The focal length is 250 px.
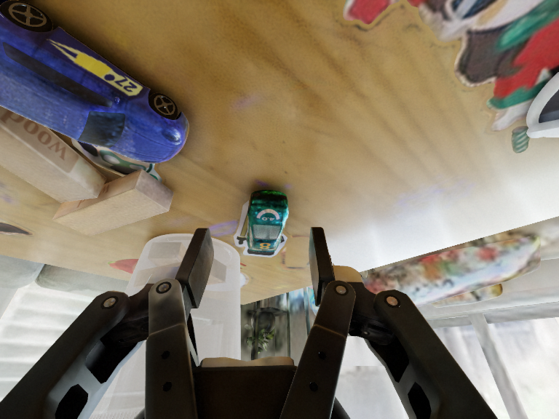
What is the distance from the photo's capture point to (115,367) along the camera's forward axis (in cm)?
9.7

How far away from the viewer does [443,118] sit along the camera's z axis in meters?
0.116

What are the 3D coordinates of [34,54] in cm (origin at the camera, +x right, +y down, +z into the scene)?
(-7.2, -4.6, 7.5)

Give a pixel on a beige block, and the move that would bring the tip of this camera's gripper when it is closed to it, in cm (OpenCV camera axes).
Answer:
(135, 201), offset (-7.1, -2.0, -0.5)

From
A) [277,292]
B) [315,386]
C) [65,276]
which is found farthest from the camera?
[65,276]

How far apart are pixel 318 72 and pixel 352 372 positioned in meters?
1.303

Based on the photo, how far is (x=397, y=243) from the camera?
0.223 metres

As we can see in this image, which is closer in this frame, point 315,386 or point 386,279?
point 315,386

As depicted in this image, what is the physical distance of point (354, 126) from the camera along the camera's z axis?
0.391 ft

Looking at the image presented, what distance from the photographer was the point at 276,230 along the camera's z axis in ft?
0.558

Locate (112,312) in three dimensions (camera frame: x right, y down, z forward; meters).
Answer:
(-0.061, 0.037, 0.092)

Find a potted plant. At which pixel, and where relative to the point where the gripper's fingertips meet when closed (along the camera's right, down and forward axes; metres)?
(268, 318), offset (-0.061, 0.722, 1.554)

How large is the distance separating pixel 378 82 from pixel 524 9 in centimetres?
4.6

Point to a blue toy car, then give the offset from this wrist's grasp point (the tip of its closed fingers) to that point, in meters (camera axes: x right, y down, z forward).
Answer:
(153, 131), offset (-0.038, -0.046, -0.051)

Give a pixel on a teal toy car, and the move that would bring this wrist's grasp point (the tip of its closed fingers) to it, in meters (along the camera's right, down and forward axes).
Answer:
[266,220], offset (0.002, -0.008, 0.014)

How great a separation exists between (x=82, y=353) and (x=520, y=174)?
22.5cm

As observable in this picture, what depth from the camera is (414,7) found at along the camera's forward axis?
81 millimetres

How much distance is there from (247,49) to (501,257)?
1.237 metres

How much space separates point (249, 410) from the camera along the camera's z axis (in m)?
0.070

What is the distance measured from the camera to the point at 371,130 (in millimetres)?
121

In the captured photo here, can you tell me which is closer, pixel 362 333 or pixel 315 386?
pixel 315 386

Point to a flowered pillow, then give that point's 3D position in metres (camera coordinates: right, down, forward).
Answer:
[515, 257], at (0.881, 0.178, 0.943)
